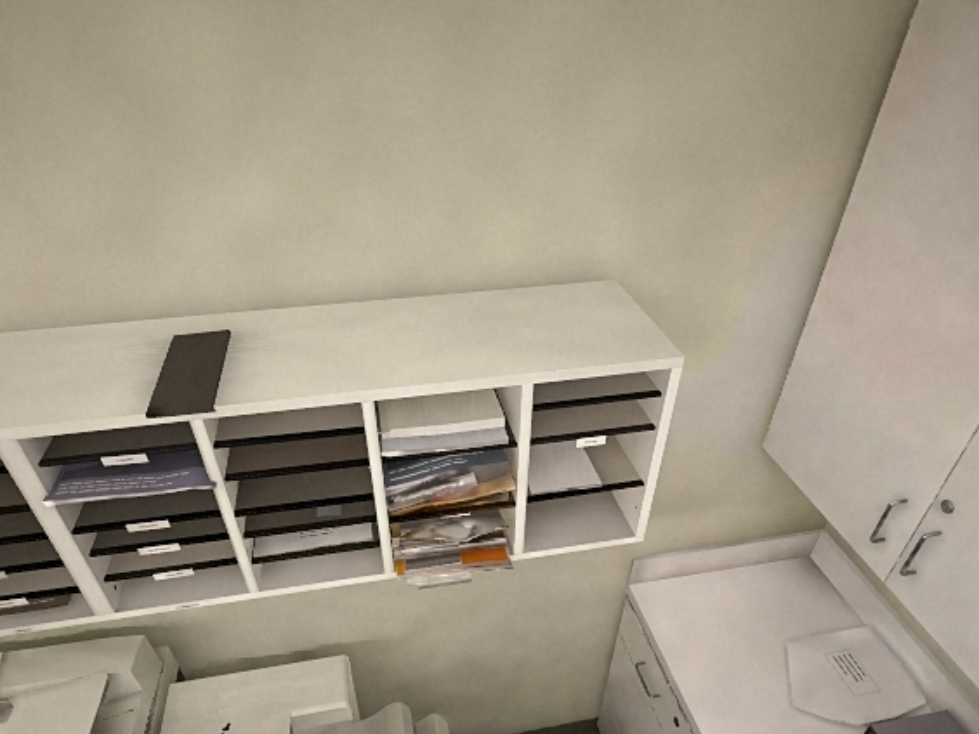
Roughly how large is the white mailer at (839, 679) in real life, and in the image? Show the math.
Actual size ≈ 30.6 cm
Edges: (791, 688), (905, 667)
Size in the image = sqrt((905 - 791)^2 + (688 - 667)^2) = 116 px
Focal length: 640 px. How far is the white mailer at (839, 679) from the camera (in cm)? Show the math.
Distance = focal length * actual size / size in the image = 640 * 30.6 / 116 = 168.8 cm
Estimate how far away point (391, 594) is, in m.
1.698
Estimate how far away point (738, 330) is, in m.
1.382
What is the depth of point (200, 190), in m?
1.014
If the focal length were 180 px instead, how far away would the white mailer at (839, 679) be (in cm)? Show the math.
Distance = focal length * actual size / size in the image = 180 * 30.6 / 116 = 47.5 cm
